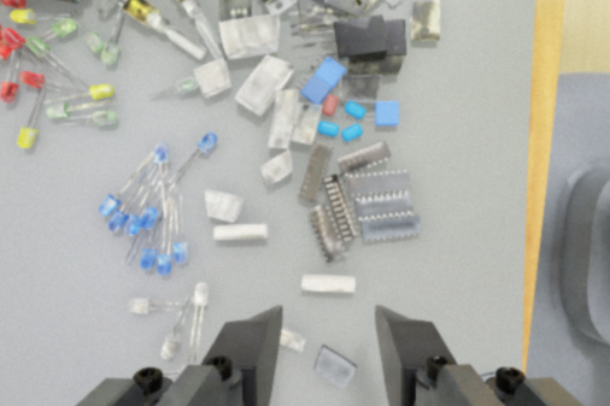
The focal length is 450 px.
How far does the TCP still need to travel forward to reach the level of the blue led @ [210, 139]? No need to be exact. About 3 cm
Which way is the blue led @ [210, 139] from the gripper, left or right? Left
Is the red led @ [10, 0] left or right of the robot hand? Left
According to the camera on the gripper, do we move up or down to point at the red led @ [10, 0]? Up
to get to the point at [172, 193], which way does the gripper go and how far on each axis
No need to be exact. Left 7 cm / up 4 cm / forward 4 cm
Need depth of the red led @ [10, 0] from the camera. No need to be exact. About 19 cm
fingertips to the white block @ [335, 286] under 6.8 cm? Yes
